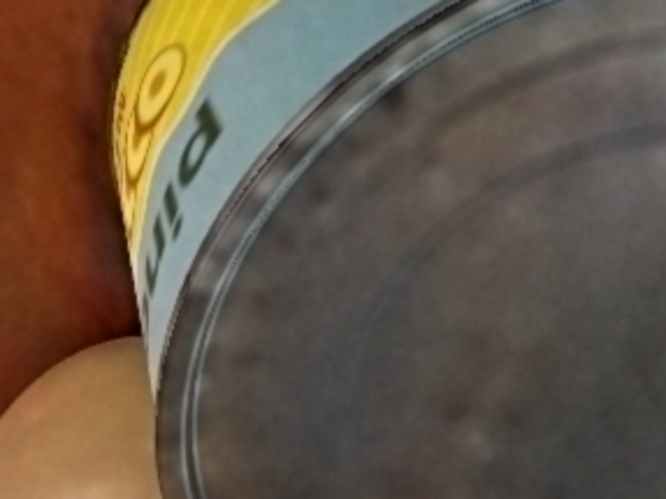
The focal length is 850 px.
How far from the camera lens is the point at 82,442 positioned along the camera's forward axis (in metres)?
0.093

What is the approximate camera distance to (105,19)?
0.093 metres

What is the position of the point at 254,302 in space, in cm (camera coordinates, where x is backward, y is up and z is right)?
(-5.5, -0.3, -0.5)

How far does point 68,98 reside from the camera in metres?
0.097

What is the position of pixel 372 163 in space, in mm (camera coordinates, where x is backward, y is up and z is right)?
(-53, 5, 2)

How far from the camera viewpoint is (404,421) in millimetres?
64

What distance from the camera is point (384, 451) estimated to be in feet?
0.214

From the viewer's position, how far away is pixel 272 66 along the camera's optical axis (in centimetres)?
5.7

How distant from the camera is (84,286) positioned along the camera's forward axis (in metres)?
0.110

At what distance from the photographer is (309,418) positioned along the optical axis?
0.062m

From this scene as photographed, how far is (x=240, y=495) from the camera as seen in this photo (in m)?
0.063
